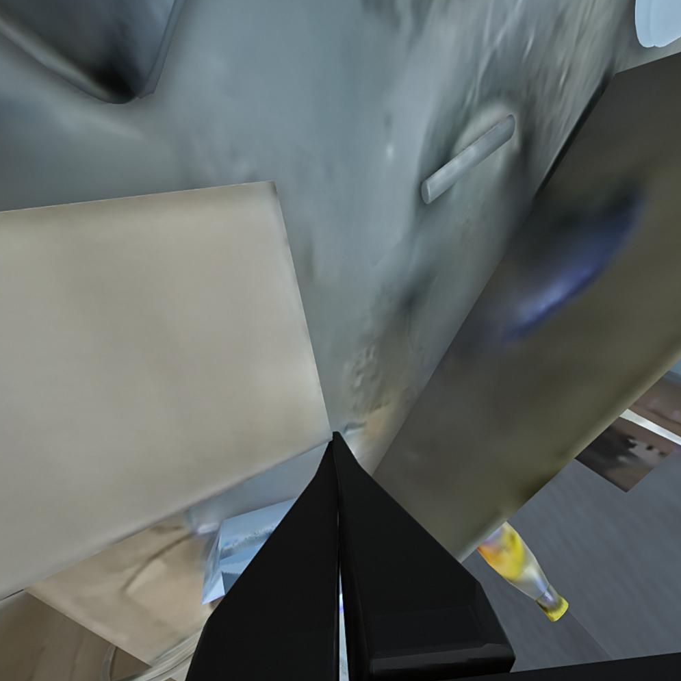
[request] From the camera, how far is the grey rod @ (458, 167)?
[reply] approximately 11.0 cm
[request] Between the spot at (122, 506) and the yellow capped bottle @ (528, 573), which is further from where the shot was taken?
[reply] the yellow capped bottle @ (528, 573)
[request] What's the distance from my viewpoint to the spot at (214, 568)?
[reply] approximately 14.0 cm
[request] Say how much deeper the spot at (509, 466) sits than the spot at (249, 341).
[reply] approximately 8.7 cm
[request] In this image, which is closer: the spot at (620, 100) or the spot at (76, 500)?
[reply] the spot at (76, 500)
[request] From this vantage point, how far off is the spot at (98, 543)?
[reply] approximately 7.1 cm
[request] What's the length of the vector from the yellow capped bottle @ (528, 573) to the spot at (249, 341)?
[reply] approximately 48.0 cm
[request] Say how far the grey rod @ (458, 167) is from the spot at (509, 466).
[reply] approximately 18.2 cm
